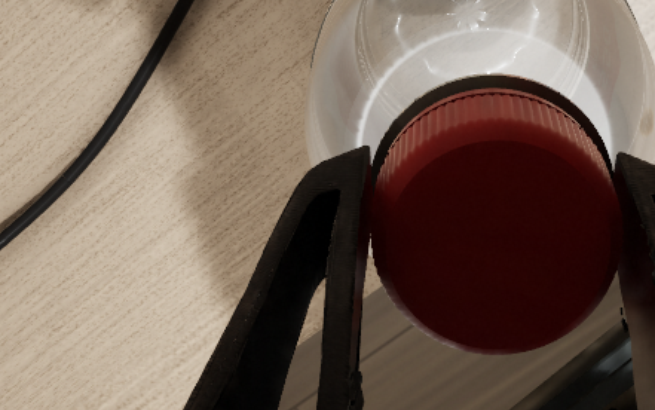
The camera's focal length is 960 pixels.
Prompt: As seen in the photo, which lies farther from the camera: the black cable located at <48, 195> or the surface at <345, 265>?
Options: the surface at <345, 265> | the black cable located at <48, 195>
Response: the black cable located at <48, 195>

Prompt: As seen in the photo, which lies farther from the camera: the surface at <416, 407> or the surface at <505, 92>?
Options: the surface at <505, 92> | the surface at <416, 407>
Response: the surface at <416, 407>

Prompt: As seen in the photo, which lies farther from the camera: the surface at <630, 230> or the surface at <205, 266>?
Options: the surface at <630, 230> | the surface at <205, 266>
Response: the surface at <205, 266>

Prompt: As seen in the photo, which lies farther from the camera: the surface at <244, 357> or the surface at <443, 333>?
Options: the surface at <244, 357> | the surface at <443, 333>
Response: the surface at <443, 333>

